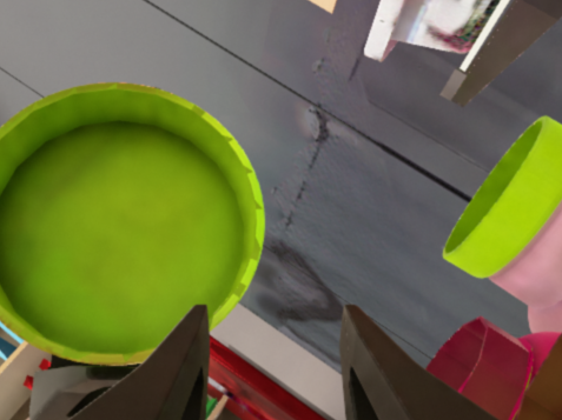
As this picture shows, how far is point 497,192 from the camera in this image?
12.81 inches

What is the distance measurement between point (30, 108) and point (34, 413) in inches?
4.48

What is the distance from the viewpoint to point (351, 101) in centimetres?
82.9

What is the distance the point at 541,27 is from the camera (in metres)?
0.40

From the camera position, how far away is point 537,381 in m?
0.16

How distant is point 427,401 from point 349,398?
0.129ft

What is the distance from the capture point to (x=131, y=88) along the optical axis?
6.72 inches

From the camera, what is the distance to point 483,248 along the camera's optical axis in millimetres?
258

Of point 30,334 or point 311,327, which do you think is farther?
point 311,327

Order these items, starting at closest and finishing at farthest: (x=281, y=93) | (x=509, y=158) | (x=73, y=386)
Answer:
(x=73, y=386) → (x=509, y=158) → (x=281, y=93)

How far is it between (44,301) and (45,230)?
24 mm

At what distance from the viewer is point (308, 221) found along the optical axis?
113.8 centimetres

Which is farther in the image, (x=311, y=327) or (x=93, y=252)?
(x=311, y=327)

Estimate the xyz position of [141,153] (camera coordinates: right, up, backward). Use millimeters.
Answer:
(-49, 20, -188)

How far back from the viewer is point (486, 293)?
97.7 centimetres

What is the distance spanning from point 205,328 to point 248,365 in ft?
5.25

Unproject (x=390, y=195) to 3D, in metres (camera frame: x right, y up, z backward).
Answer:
(0.189, 0.024, -0.933)

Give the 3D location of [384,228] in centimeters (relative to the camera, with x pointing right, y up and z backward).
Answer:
(19.4, -3.6, -100.8)

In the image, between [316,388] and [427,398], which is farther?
[316,388]

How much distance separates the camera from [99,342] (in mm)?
165

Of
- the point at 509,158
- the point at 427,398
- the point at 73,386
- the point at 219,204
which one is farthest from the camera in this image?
the point at 509,158

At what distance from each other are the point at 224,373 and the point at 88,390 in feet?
5.22

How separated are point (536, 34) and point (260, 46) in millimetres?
517
